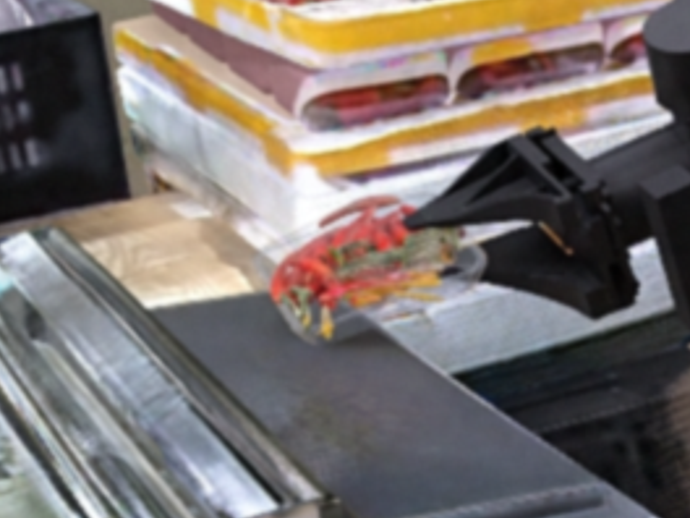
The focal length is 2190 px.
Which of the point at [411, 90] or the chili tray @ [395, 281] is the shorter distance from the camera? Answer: the chili tray @ [395, 281]
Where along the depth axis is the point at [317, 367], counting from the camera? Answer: around 4.0 feet
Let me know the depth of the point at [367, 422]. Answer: around 3.7 feet
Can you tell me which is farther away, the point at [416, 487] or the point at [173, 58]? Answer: the point at [173, 58]
